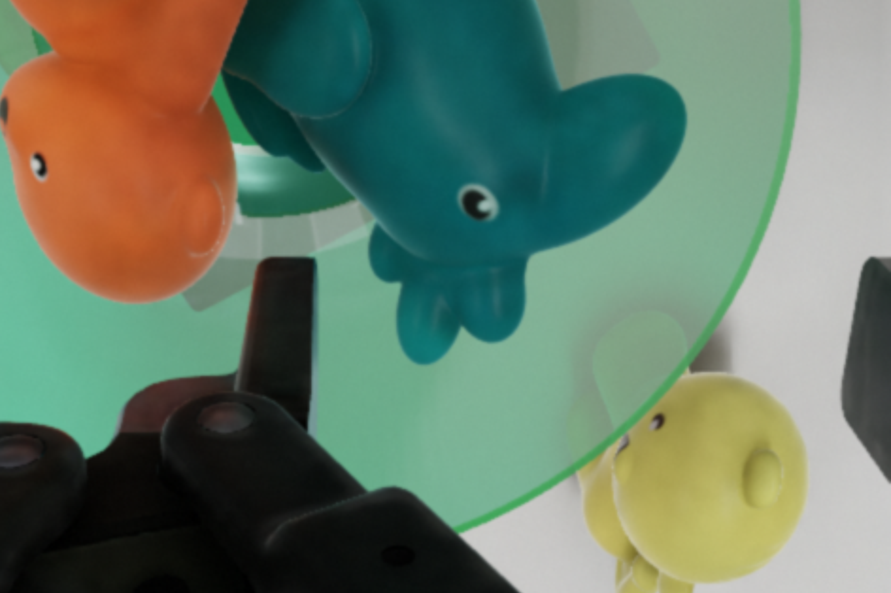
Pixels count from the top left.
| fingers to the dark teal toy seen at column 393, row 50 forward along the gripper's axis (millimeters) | 47 |
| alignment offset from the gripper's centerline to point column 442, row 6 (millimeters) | 14 left, 27 up |
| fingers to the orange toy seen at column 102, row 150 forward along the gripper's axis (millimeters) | 43 |
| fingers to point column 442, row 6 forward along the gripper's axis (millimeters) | 50 |
